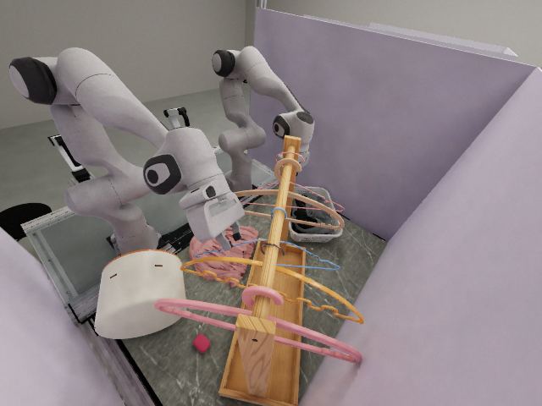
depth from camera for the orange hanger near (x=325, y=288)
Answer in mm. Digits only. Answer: 436
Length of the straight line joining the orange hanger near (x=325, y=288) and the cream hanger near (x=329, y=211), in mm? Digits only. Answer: 295
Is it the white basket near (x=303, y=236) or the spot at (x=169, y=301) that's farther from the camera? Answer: white basket near (x=303, y=236)
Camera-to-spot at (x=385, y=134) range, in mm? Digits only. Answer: 960
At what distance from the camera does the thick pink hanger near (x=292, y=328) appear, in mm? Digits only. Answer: 381
